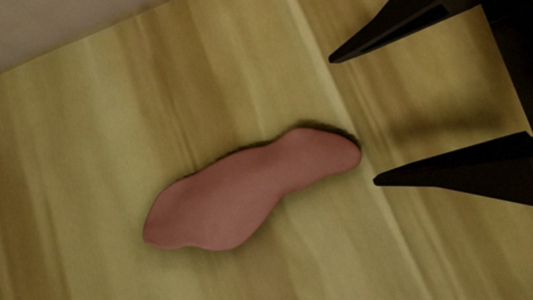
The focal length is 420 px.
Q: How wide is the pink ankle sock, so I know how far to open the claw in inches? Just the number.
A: 1.9
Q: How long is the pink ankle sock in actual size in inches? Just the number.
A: 5.9
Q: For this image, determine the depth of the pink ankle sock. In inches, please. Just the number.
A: 10.6
